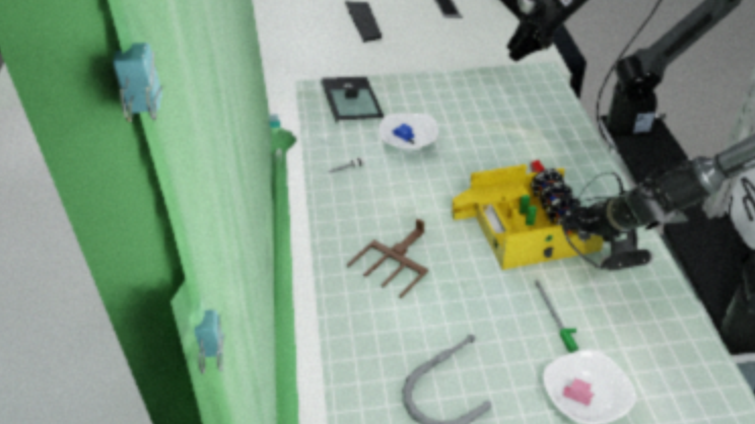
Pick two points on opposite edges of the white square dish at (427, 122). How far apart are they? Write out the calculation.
Real size ≈ 12.5 cm
Edges: (380, 131), (437, 131)
Size in the image = 437 - 380 = 57 px
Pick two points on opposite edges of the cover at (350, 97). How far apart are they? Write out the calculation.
Real size ≈ 11.6 cm
Edges: (327, 100), (375, 94)
Size in the image = √((375 - 327)² + (100 - 94)²) = 48 px
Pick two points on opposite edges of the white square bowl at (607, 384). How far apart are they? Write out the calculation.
Real size ≈ 11.6 cm
Edges: (572, 353), (606, 421)
Size in the image = √((606 - 572)² + (421 - 353)²) = 76 px
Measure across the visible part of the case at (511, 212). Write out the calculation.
Real size ≈ 23.3 cm
Edges: (471, 172), (557, 259)
Size in the image = √((557 - 471)² + (259 - 172)²) = 122 px
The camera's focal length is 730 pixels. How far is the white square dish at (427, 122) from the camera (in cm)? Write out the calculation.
Depth = focal length × real size / size in the image = 730 × 12.5 / 57 = 160.1 cm
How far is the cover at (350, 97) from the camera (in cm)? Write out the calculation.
Depth = focal length × real size / size in the image = 730 × 11.6 / 48 = 176.4 cm
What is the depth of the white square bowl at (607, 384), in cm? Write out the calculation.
Depth = focal length × real size / size in the image = 730 × 11.6 / 76 = 111.4 cm
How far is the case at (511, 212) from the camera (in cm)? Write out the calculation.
Depth = focal length × real size / size in the image = 730 × 23.3 / 122 = 139.4 cm
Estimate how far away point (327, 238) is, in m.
1.374
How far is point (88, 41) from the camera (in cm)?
39.4
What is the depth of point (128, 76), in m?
0.399
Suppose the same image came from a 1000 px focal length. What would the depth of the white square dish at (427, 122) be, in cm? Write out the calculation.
Depth = focal length × real size / size in the image = 1000 × 12.5 / 57 = 219.3 cm
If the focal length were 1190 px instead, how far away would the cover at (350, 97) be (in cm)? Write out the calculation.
Depth = focal length × real size / size in the image = 1190 × 11.6 / 48 = 287.6 cm
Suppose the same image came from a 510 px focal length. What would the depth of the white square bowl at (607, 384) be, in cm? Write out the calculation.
Depth = focal length × real size / size in the image = 510 × 11.6 / 76 = 77.8 cm
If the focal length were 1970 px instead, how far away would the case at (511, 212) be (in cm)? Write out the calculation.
Depth = focal length × real size / size in the image = 1970 × 23.3 / 122 = 376.2 cm
